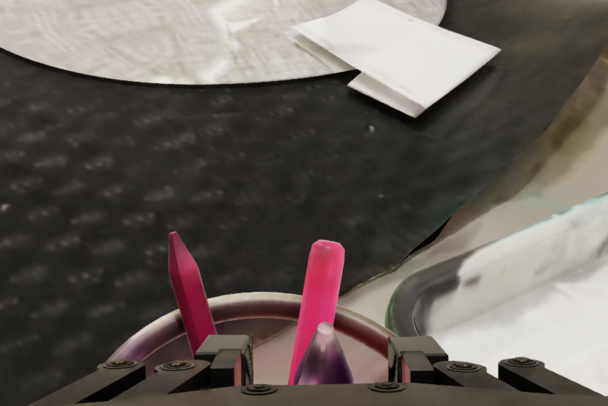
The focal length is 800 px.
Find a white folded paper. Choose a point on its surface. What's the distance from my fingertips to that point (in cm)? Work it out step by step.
Where the fingertips would meet: at (320, 373), depth: about 16.0 cm
White folded paper: at (397, 61), depth: about 45.6 cm
Forward = object depth - fingertip depth = 45.6 - 16.0 = 29.6 cm
Right of the fingertips: about 4.7 cm
Down from the fingertips: about -11.4 cm
Total distance = sqrt(forward^2 + right^2 + down^2) = sqrt(29.6^2 + 4.7^2 + (-11.4)^2) = 32.1 cm
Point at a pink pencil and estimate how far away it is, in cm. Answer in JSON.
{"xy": [199, 330], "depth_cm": 19.0}
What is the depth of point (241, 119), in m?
0.416
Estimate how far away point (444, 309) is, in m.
0.292
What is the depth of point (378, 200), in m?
0.389
